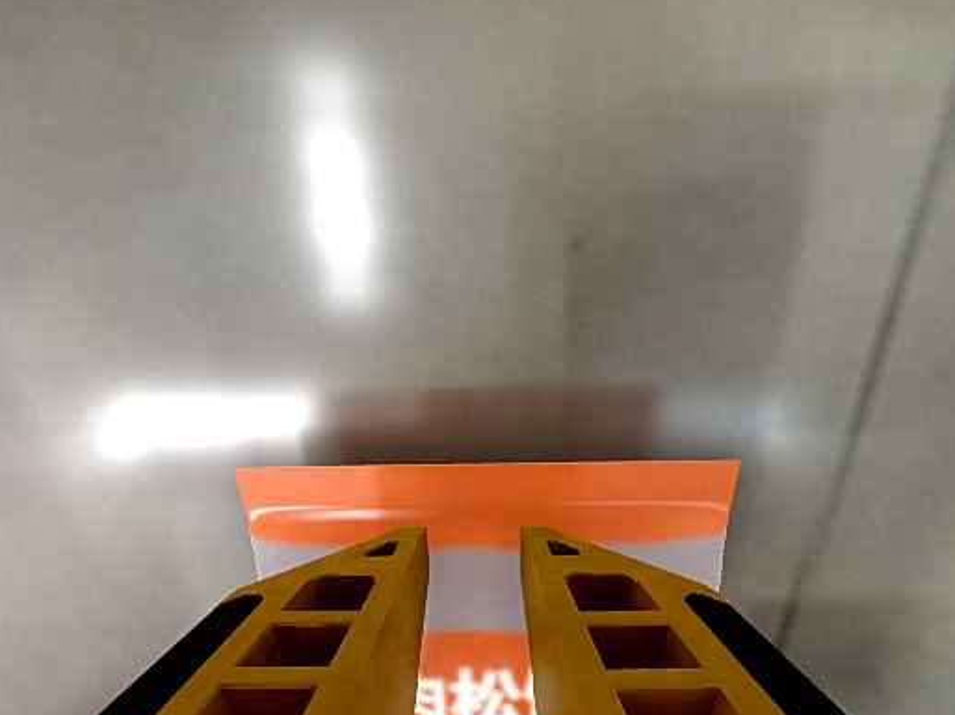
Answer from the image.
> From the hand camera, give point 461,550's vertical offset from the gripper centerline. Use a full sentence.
In the tool frame, point 461,550's up/down displacement from the approach line is 0.9 centimetres down.
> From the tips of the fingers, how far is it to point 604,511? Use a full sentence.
From the end effector fingertips to point 604,511 it is 3.5 centimetres.
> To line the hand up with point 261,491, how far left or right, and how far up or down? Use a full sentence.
The sideways and vertical offset from the gripper's axis to point 261,491 is 5.2 centimetres left and 0.2 centimetres up.
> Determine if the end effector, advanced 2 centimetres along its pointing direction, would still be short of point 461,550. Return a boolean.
false
